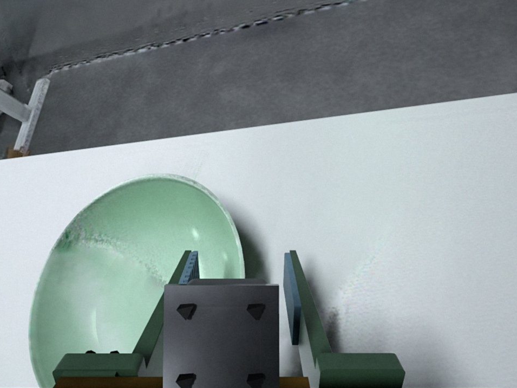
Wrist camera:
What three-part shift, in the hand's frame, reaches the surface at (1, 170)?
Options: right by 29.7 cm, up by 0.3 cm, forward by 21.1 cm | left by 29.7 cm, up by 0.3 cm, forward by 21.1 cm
left by 29.7 cm, up by 0.3 cm, forward by 21.1 cm
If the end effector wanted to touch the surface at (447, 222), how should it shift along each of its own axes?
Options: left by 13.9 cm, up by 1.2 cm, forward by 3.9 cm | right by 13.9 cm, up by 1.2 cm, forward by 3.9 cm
right by 13.9 cm, up by 1.2 cm, forward by 3.9 cm
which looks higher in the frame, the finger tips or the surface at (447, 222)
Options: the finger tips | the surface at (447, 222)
the surface at (447, 222)
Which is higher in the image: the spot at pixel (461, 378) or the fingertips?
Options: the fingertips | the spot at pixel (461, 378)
the fingertips
